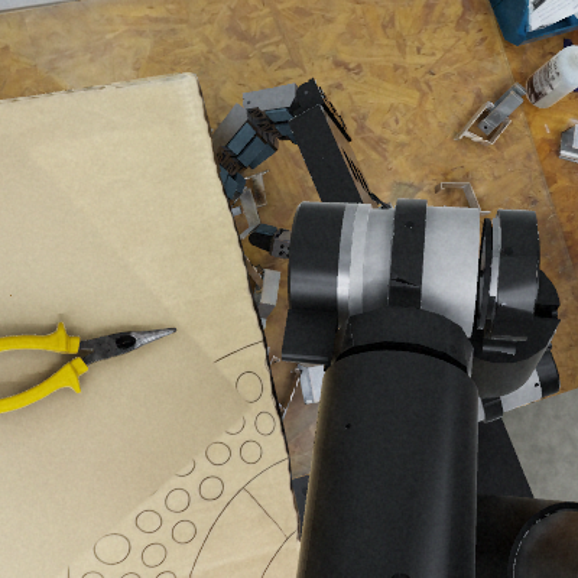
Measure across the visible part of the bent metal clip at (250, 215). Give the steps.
True size ≈ 4.6 cm
Edge pixels: (250, 189), (250, 232)
Size in the image = 232 − 189 = 43 px
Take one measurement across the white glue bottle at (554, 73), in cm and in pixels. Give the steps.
True size ≈ 4.8 cm
Edge pixels: (546, 62), (569, 92)
Size in the image = √((569 − 546)² + (92 − 62)²) = 38 px
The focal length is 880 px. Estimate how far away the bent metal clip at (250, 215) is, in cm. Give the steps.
Distance from the camera = focal length × true size / size in the image = 880 × 4.6 / 43 = 94.1 cm
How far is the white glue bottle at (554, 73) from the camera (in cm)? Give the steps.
Distance from the camera = focal length × true size / size in the image = 880 × 4.8 / 38 = 111.2 cm
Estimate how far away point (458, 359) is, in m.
0.450
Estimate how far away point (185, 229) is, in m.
0.736
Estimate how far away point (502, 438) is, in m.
1.516
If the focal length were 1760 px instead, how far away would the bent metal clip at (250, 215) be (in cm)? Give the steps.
Distance from the camera = focal length × true size / size in the image = 1760 × 4.6 / 43 = 188.3 cm
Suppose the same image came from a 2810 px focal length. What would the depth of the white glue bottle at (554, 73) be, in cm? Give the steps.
Distance from the camera = focal length × true size / size in the image = 2810 × 4.8 / 38 = 354.9 cm
